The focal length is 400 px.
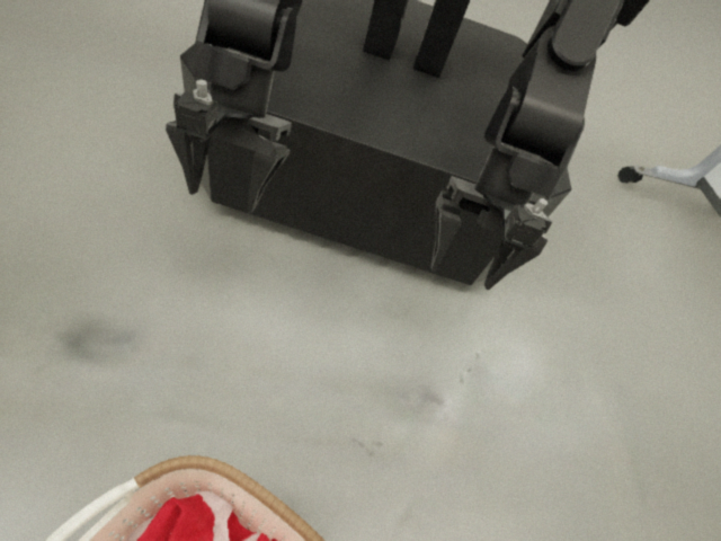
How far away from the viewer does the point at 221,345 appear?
22.81 inches

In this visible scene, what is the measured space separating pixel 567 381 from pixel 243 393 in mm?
534

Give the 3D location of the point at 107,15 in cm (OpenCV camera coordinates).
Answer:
(-64.9, -65.5, 102.2)

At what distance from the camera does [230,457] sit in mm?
498

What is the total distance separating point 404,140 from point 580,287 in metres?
0.52

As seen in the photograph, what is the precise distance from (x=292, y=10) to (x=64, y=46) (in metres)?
0.86

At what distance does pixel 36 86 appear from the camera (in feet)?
2.65

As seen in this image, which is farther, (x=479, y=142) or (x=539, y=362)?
(x=539, y=362)

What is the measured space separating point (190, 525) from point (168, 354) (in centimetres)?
24.2

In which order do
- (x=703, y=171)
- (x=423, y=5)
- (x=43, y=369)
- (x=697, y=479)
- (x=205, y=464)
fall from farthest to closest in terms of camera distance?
1. (x=703, y=171)
2. (x=423, y=5)
3. (x=697, y=479)
4. (x=43, y=369)
5. (x=205, y=464)

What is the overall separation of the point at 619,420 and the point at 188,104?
76.5 cm

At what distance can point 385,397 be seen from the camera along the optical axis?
0.59 metres

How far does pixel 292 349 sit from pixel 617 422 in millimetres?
549

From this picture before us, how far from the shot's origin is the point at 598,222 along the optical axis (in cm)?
98.7

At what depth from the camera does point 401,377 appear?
0.62m

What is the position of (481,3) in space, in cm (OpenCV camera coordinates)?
(54.2, -119.3, 178.2)

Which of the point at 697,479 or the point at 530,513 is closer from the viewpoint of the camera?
the point at 530,513

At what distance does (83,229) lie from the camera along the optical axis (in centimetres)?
63.9

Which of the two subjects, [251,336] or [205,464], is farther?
[251,336]

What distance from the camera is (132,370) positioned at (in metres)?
0.53

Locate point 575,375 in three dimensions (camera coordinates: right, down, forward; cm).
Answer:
(37.5, 18.4, 69.5)

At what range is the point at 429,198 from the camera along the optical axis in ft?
1.94

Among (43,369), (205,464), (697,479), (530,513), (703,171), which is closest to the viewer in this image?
(205,464)
